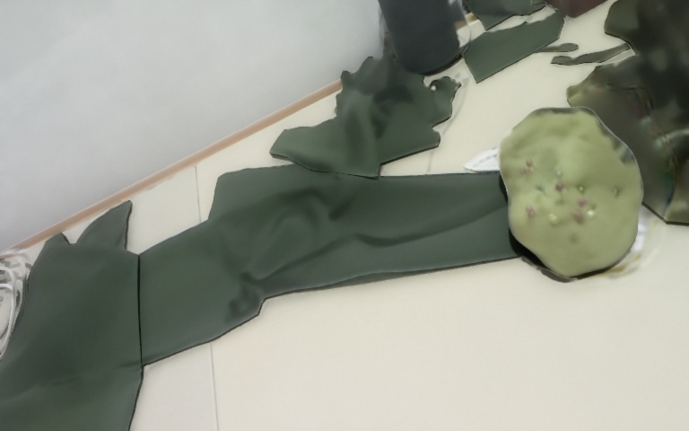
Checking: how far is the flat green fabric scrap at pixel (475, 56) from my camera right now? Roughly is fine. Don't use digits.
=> Forty-three centimetres.
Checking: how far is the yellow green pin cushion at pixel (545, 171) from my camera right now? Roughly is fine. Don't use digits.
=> Twenty-eight centimetres.
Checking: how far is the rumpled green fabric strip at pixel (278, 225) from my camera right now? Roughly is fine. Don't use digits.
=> Thirty-eight centimetres.
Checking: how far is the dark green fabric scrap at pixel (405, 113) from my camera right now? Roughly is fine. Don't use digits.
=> Forty-one centimetres.
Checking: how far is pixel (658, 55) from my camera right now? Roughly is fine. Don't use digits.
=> Thirty-five centimetres.
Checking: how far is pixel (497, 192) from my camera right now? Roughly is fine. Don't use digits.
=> Thirty-three centimetres.
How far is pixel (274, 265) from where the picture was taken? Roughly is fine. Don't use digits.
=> Thirty-five centimetres.
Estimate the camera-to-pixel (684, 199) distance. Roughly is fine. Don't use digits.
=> Twenty-eight centimetres.
